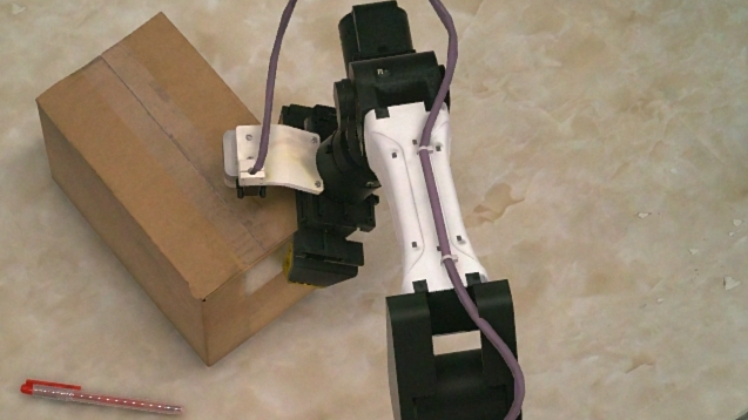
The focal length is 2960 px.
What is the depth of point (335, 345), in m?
2.56
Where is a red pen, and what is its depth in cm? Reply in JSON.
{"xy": [81, 398], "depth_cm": 253.6}
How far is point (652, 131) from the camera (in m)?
2.63
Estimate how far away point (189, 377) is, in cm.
255.2
